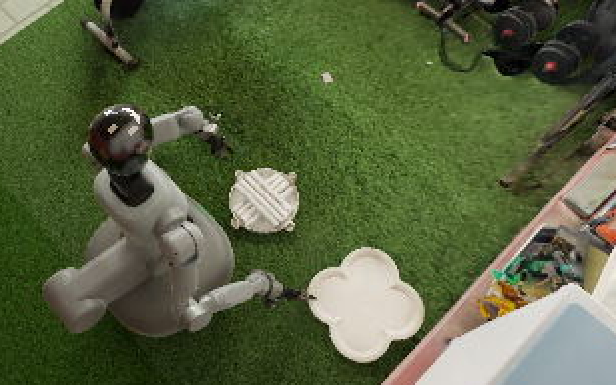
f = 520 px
Is the distance from the camera to the white round tray at <270, 228> greater than the distance to the dumbbell at <577, 46>?
No.
Is pixel <288, 76> out past 5.7 ft from the camera?
Yes.
Which of pixel <210, 222> and the long dark pole at <599, 90> is at the front, depth-wise? Tell me briefly.
Closer: pixel <210, 222>
Quick one: depth of the white clover-shaped tray at <367, 312>? Tell me briefly.
Roughly 7.4 ft from the viewpoint.
So how much further back is pixel <425, 236> than pixel <172, 124>, then? Tell me briefly.
by 1.3 ft
